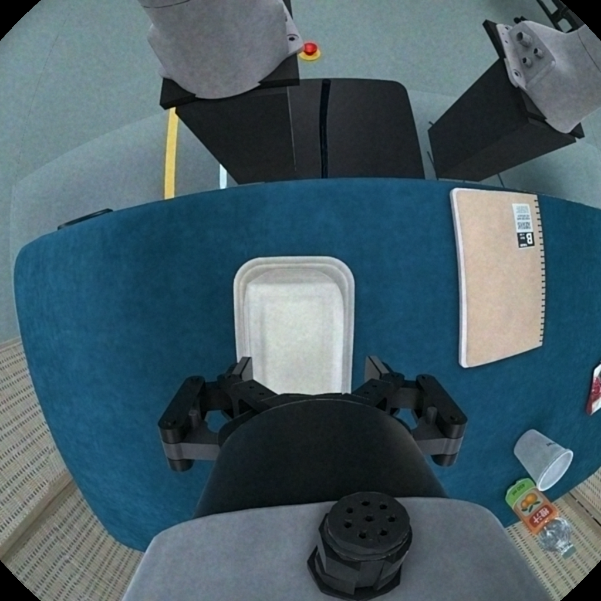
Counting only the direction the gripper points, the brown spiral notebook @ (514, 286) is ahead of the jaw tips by 7 cm.
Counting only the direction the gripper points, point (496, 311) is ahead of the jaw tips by 7 cm.
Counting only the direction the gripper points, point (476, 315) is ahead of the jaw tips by 7 cm.
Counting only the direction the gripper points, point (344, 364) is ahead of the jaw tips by 8 cm.
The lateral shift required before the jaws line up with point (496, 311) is 23 cm to the right.
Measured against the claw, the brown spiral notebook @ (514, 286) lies right.
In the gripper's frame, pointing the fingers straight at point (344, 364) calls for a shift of 4 cm to the right and 3 cm down.
